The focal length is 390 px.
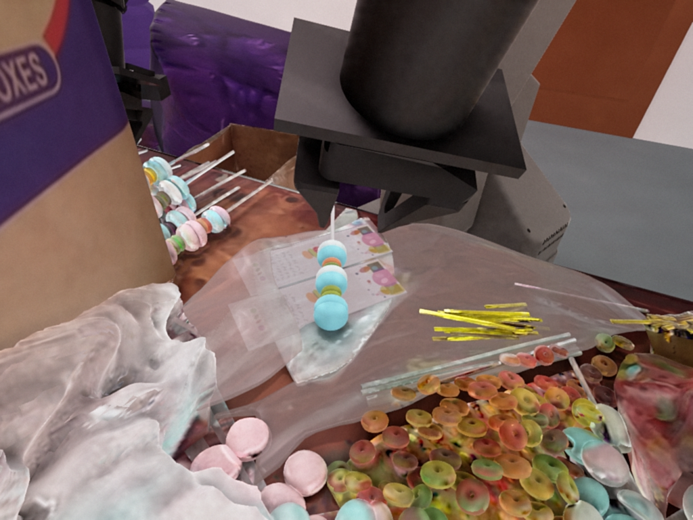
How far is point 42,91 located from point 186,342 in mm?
152

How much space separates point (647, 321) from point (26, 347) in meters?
0.386

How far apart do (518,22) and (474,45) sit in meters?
0.015

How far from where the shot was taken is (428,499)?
0.195m

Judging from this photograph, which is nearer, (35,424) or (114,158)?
(35,424)

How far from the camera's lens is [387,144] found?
149 mm

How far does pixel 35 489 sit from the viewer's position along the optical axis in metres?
0.174

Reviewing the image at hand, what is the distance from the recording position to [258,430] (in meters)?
0.237

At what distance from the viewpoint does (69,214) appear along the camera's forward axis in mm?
215

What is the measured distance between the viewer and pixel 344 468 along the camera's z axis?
225mm

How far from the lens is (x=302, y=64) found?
158mm

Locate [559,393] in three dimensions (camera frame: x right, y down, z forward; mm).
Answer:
(143, 89, 260)

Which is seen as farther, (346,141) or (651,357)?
(651,357)

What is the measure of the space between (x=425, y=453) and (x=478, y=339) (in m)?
0.112

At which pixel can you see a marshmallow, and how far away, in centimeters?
(296, 473), 22.0 centimeters

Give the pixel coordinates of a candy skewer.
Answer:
[187, 237]

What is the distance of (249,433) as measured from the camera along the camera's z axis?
0.768 ft

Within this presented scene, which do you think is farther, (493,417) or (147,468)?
(493,417)

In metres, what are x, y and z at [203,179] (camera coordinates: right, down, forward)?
(-0.188, -0.106, 0.510)
